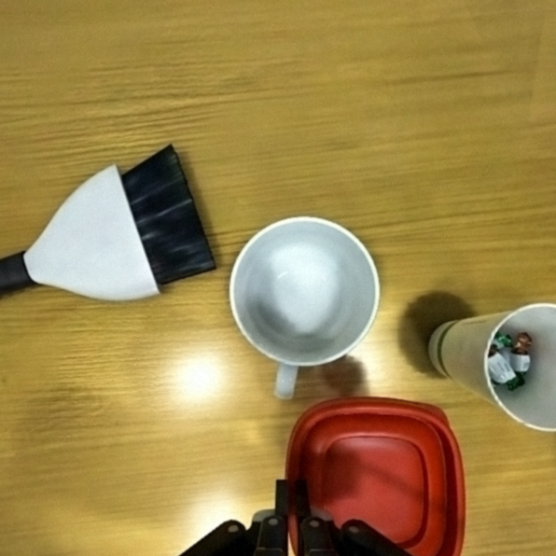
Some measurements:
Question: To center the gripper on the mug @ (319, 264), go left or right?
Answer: Right

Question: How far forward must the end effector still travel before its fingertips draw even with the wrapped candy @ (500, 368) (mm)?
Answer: 61 mm

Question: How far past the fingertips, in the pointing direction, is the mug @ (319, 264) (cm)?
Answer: 10.7 cm

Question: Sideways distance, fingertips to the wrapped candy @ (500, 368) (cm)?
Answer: Right by 18.4 cm

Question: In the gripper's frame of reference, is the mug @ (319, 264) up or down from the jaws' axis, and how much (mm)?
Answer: Up by 173 mm

